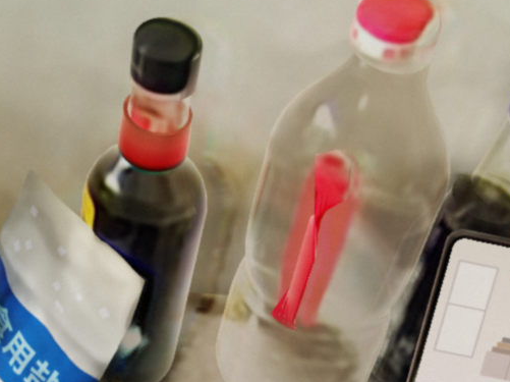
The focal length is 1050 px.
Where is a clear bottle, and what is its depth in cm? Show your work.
Location: (369, 236)
Edges: (250, 212), (419, 257)
Size in the image = sqrt((419 - 250)^2 + (257 - 212)^2) = 175 px
True size ≈ 9.2 cm
Depth = focal length * true size / size in the image = 1050 * 9.2 / 175 = 55.2 cm
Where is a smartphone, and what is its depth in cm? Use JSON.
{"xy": [479, 366], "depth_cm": 59.7}
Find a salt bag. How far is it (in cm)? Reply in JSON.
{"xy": [30, 372], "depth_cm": 56.1}
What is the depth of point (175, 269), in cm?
55.6
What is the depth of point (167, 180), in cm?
52.1
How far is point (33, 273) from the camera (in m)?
0.558
